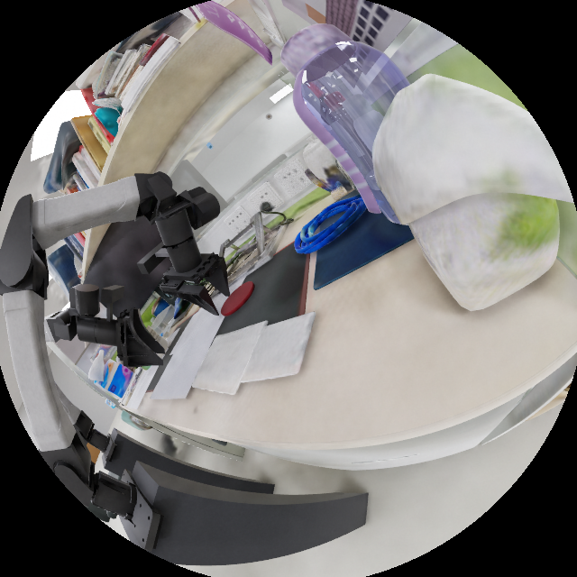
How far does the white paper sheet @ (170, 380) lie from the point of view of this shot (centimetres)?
32.5

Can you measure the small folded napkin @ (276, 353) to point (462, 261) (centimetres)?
16.9

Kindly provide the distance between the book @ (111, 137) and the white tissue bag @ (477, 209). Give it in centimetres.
64.9

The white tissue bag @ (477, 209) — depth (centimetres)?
6.6

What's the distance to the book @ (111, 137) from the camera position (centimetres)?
26.5

